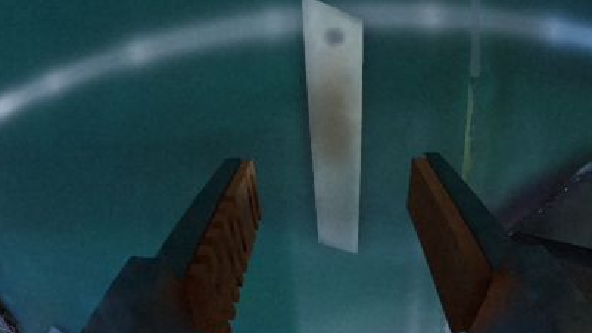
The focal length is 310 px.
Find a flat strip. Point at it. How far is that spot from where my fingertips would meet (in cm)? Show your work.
Where the fingertips would meet: at (333, 184), depth ≈ 7.4 cm
Flat strip: at (339, 218), depth ≈ 12.2 cm
Ahead = object depth - fingertip depth = 12.2 - 7.4 = 4.8 cm
Right of the fingertips ≈ 0.2 cm
Down from the fingertips ≈ 1.4 cm
Distance = √(ahead² + right² + down²) = √(4.8² + 0.2² + 1.4²) = 5.0 cm
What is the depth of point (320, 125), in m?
0.103
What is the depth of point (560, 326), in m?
0.023
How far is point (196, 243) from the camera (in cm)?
4.4
